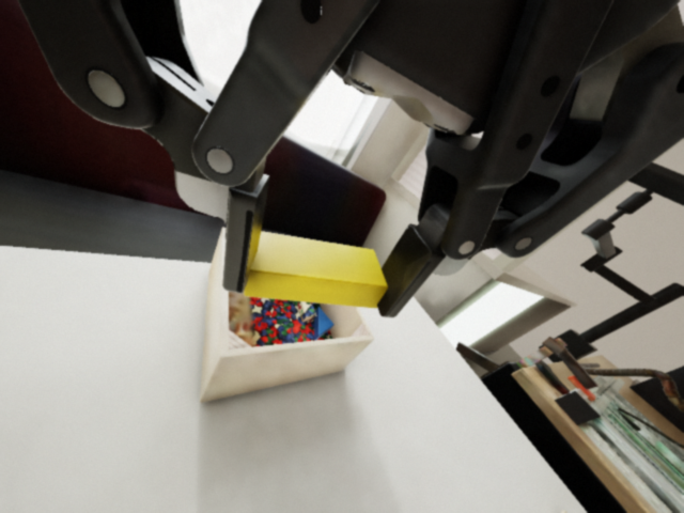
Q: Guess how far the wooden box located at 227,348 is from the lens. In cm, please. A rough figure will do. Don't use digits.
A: Twelve centimetres.
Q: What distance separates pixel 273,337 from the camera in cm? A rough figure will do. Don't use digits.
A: Twenty centimetres.
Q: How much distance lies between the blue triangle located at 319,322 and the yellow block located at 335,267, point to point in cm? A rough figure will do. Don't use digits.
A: Sixteen centimetres.
